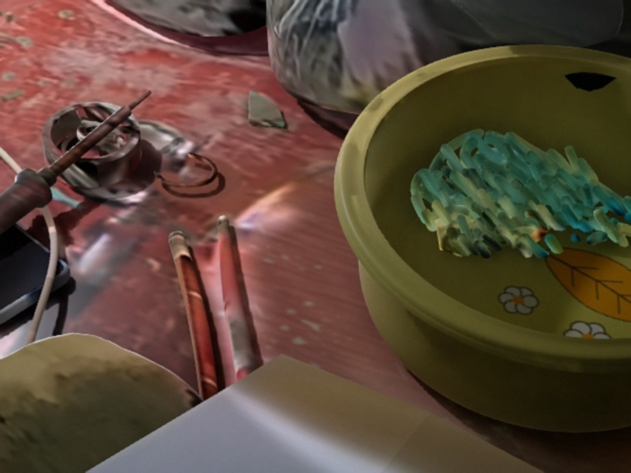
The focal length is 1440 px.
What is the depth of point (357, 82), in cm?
81.4
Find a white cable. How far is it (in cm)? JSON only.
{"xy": [52, 260], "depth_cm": 75.7}
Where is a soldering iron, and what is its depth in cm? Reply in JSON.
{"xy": [33, 191], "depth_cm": 77.5}
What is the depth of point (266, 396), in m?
0.660
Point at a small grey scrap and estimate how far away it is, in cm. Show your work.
Location: (258, 107)
Opposite edges: (248, 107), (279, 110)
Apparent size = sqrt((279 - 248)^2 + (110 - 107)^2) = 31 px
Physical size: about 1.9 cm
Depth = focal length * physical size / apparent size = 1440 * 1.9 / 31 = 88.3 cm
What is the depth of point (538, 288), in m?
0.768
